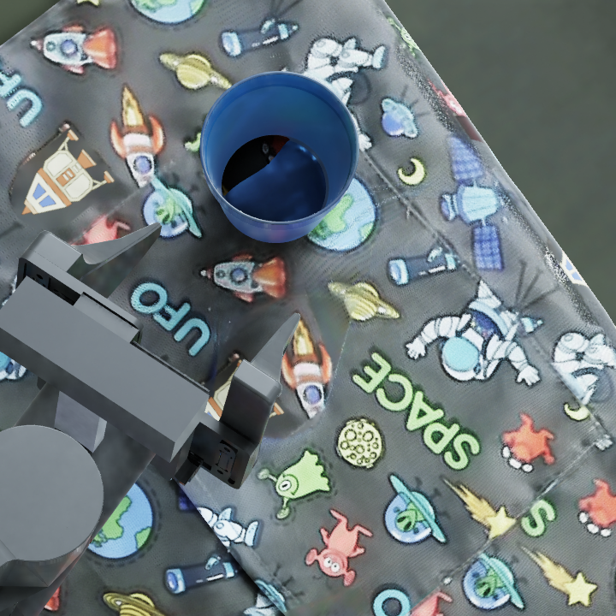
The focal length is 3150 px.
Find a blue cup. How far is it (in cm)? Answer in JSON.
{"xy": [299, 171], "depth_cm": 156.4}
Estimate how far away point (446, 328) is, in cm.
155.9
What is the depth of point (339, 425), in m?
1.544
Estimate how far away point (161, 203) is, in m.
1.554
